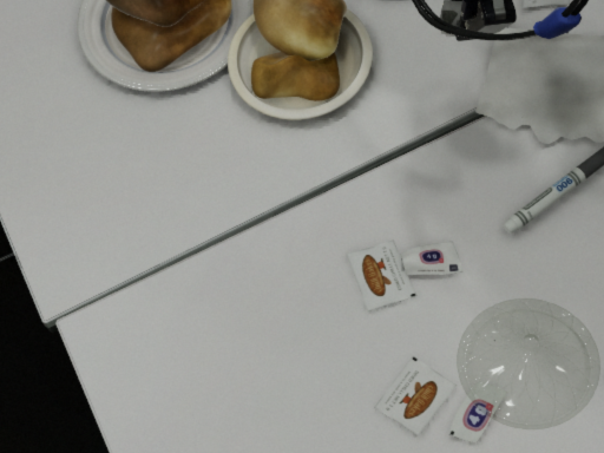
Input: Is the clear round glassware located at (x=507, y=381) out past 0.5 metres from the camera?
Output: yep
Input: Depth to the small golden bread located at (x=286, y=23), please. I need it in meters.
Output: 1.33
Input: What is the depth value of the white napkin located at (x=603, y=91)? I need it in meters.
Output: 1.33
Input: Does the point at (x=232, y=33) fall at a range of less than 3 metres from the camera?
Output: yep
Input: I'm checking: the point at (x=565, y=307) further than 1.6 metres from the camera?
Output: nope
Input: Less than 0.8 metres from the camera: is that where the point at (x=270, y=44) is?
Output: nope
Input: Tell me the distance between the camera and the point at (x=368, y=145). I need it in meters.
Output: 1.33
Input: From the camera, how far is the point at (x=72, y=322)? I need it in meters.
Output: 1.28
